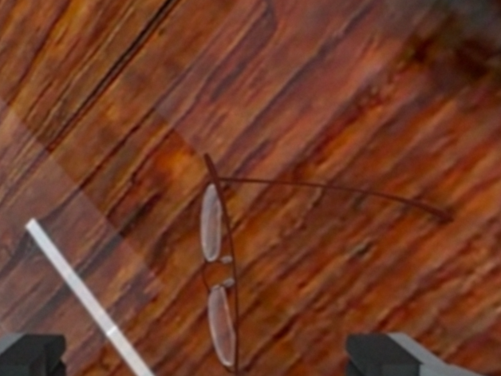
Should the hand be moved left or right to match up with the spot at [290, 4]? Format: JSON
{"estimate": "right"}
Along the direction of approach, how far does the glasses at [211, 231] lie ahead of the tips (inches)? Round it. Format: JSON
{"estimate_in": 4}
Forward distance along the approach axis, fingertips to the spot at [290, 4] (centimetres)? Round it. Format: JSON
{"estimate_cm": 11}
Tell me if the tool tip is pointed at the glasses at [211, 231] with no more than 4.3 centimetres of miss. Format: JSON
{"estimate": true}
